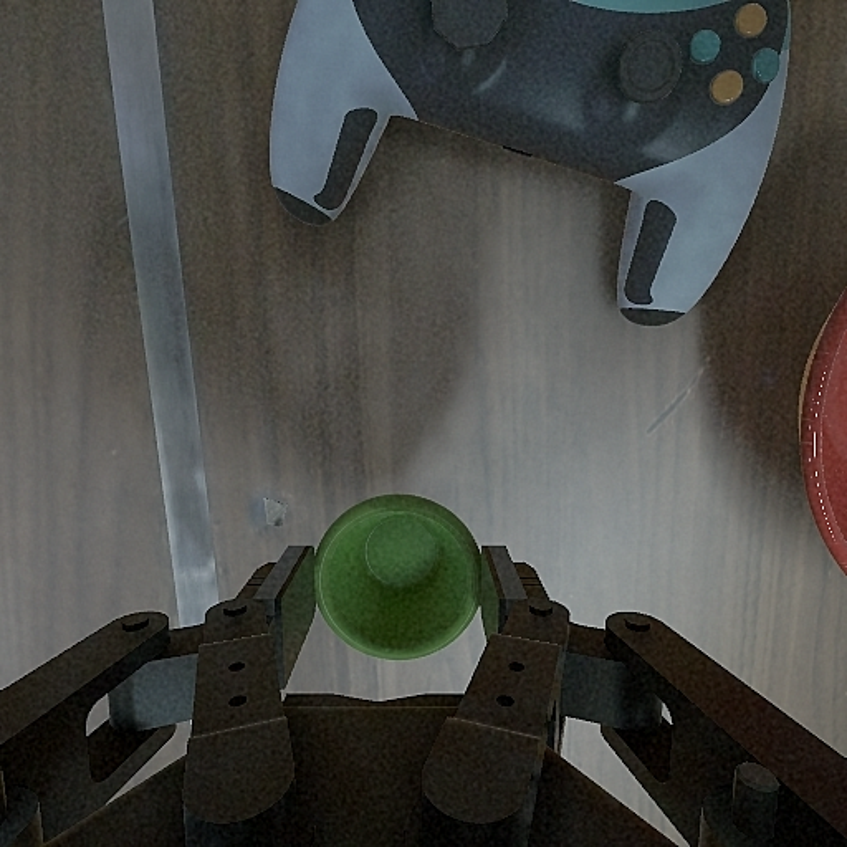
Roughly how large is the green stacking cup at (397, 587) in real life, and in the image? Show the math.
Real span ~ 5.1 cm
Opposite edges: (397, 492), (397, 660)
Apparent span = 660 - 492 = 168 px
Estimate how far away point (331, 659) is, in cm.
24.0
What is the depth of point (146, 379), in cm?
21.7
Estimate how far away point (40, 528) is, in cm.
22.8
